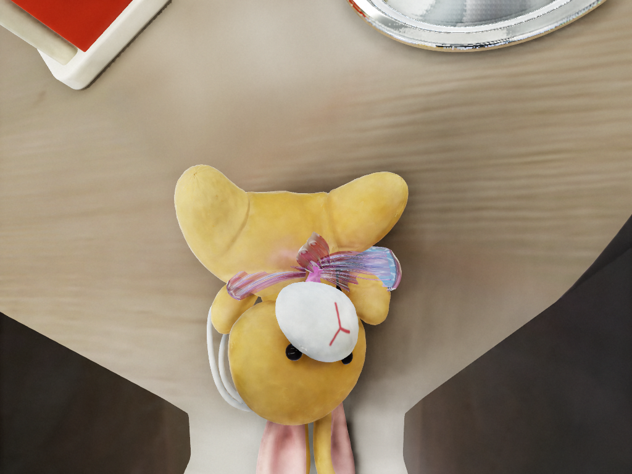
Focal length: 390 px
Nearer to camera: the spot at column 192, row 296, or the spot at column 220, row 176? Return JSON. Answer: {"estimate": "spot at column 220, row 176"}
Estimate depth: the spot at column 544, row 314. Measure in cm. Return JSON. Answer: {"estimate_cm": 3.9}
Does the orange toy at column 273, row 350 fall at a range of less than 20 cm from the camera? Return JSON. Answer: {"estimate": true}
Tell me the distance from the viewpoint to the spot at column 564, row 272. Measure in cm. Return JSON. Answer: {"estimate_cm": 10.0}
Does the spot at column 499, row 249 fall at a range of less than 7.2 cm from the camera? Return JSON. Answer: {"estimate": false}
